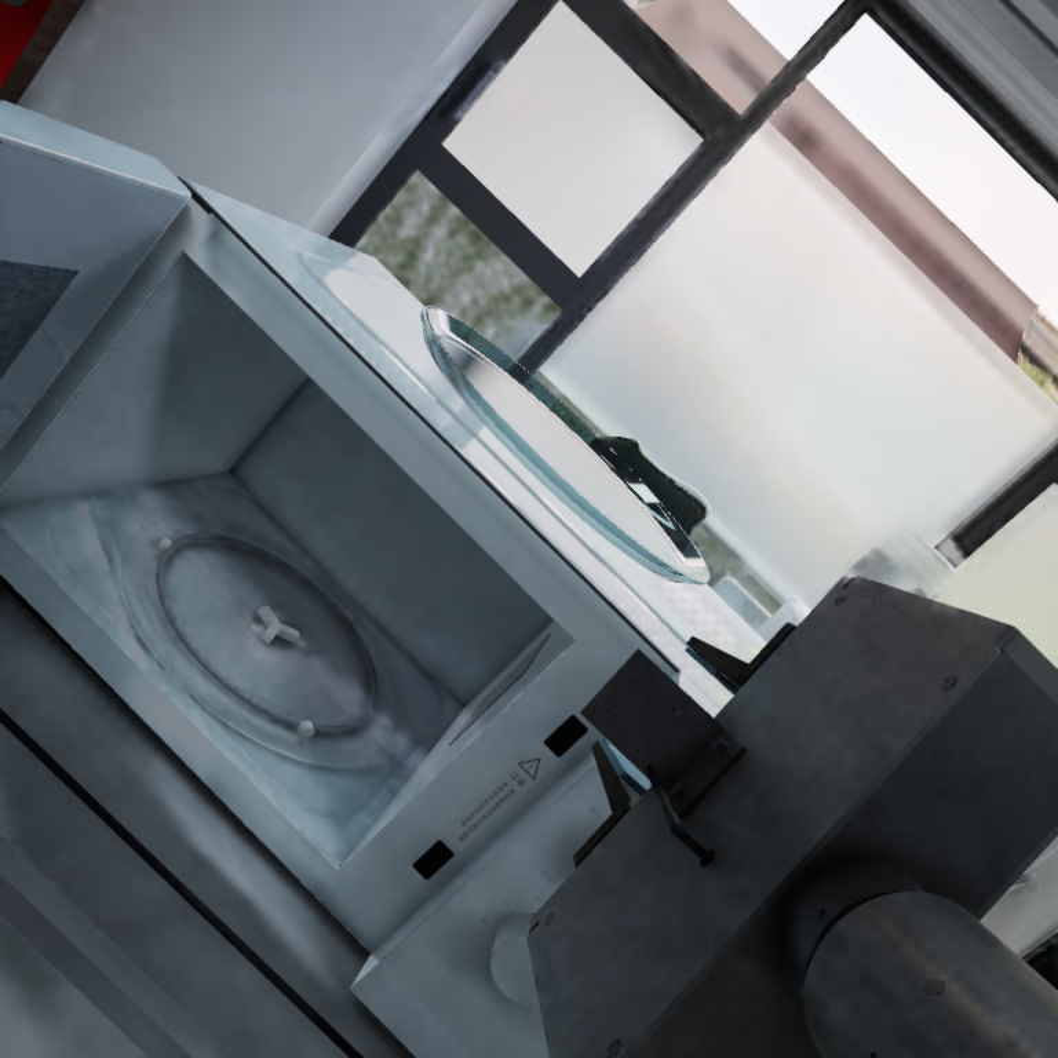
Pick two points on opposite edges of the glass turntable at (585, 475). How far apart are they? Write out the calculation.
True span ≈ 23.2 cm
Opposite edges: (421, 312), (693, 583)
Span in pixels = √((693 - 421)² + (583 - 312)²) = 384 px
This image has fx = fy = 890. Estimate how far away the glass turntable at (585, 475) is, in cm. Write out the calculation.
Distance from the camera = focal length · true span / span in pixels = 890 · 23.2 / 384 = 53.8 cm
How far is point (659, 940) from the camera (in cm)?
22.1
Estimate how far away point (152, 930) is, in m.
0.430
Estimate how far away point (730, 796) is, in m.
0.242
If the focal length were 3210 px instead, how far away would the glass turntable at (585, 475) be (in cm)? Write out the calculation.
Distance from the camera = focal length · true span / span in pixels = 3210 · 23.2 / 384 = 193.9 cm
